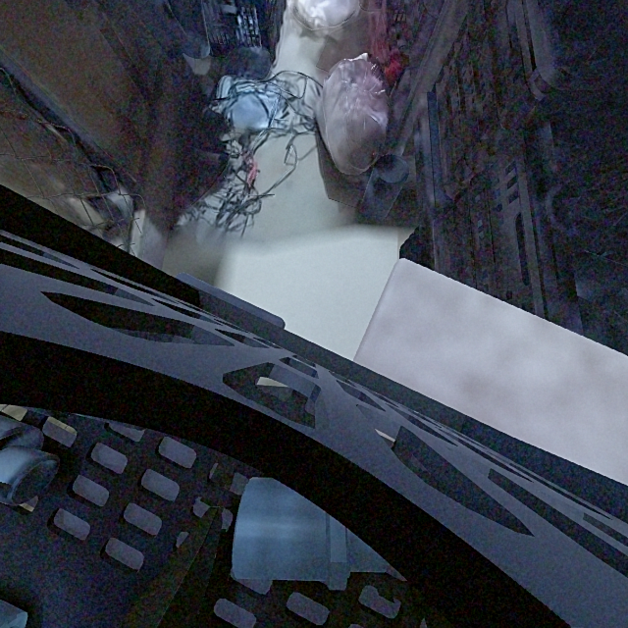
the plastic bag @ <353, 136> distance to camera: 643 mm
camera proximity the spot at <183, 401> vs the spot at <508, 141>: the spot at <183, 401>
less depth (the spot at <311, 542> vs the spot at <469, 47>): the spot at <311, 542>
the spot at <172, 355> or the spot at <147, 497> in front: the spot at <172, 355>
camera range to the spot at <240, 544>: 84 mm
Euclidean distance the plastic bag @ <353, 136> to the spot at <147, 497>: 797 mm
